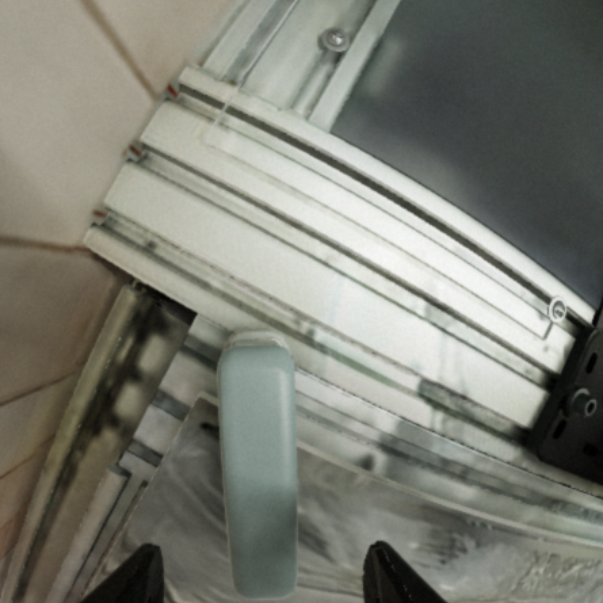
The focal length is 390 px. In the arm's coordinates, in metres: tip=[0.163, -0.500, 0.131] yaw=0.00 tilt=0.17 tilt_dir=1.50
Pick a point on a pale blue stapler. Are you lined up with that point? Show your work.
Pale blue stapler: pixel (264, 493)
Spot straight below the gripper: (263, 501)
Error right in the image ≈ 0.001 m
Error up in the image ≈ 0.003 m
Image right, in the arm's axes = (cos(yaw), sin(yaw)) = (cos(0.00), sin(0.00)) = (1.000, 0.000)
Image up, in the arm's axes = (-sin(yaw), cos(yaw)) = (0.000, 1.000)
Move = error right * image right + error up * image up = 0.001 * (1.000, 0.000) + 0.003 * (0.000, 1.000) = (0.001, 0.003) m
Target = tip + move = (0.163, -0.500) + (0.001, 0.003) = (0.164, -0.497) m
Distance to move = sqrt(0.001^2 + 0.003^2) = 0.003 m
Lined up (within 0.02 m)? 0.003 < 0.02, so yes
